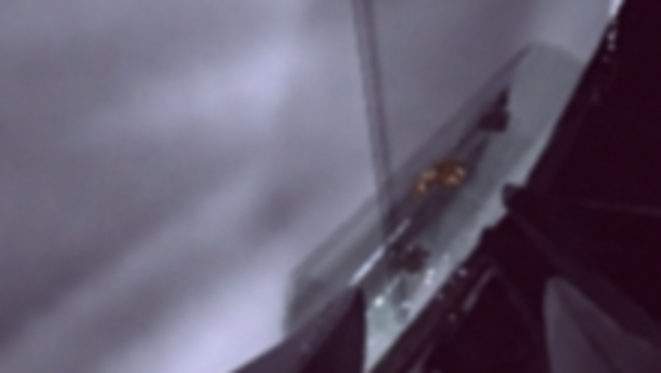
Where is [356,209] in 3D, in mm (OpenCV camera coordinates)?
(11, 8, 249)

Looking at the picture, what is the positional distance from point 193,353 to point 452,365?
1.613 ft

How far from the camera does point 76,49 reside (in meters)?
0.100

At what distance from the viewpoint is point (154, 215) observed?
0.142 metres

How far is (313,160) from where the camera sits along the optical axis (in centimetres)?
19.1

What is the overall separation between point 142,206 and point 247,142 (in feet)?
0.094

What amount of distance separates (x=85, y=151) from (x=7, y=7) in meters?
0.032

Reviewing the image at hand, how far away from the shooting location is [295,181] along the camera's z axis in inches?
7.47

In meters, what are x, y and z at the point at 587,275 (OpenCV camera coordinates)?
(0.096, 0.033, 0.238)

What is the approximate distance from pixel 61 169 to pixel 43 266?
0.067 feet

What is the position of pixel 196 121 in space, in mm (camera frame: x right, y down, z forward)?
(-25, -13, 134)

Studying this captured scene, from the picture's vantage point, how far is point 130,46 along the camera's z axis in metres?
0.108

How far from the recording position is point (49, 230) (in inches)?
4.71

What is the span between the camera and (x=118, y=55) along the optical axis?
10.7 cm

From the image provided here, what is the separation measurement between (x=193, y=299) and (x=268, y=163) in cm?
4.1

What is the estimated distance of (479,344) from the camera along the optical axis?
0.647 metres

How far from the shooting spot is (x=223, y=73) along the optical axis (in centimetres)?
13.2
